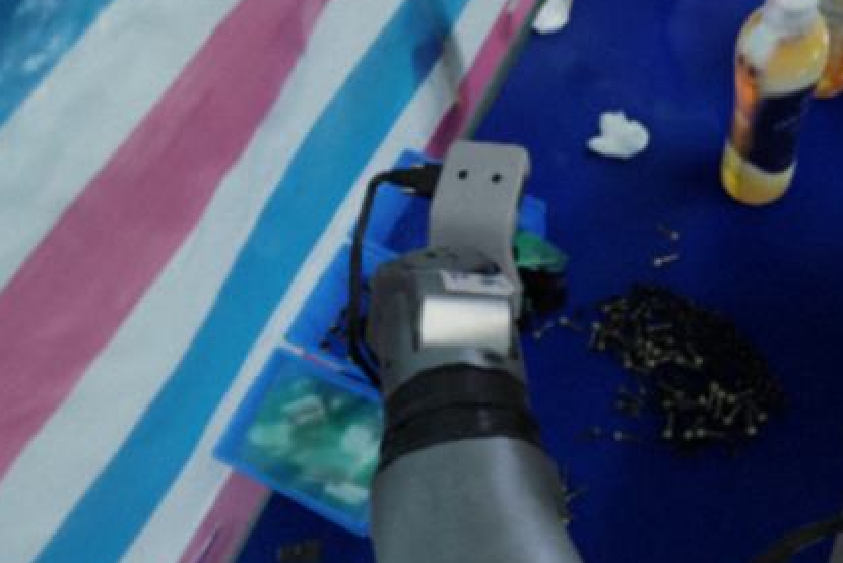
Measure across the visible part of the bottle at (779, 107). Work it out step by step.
Physical span ≈ 5.0 cm
Endpoints: (733, 102), (807, 111)
Apparent span = √((807 − 733)² + (111 − 102)²) = 75 px
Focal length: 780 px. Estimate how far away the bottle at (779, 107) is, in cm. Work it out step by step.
Depth = focal length × physical span ÷ apparent span = 780 × 5.0 ÷ 75 = 52.0 cm
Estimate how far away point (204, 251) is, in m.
0.533
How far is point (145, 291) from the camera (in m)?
0.499
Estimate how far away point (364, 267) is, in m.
0.647
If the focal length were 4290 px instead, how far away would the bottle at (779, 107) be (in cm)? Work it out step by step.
Depth = focal length × physical span ÷ apparent span = 4290 × 5.0 ÷ 75 = 286.0 cm
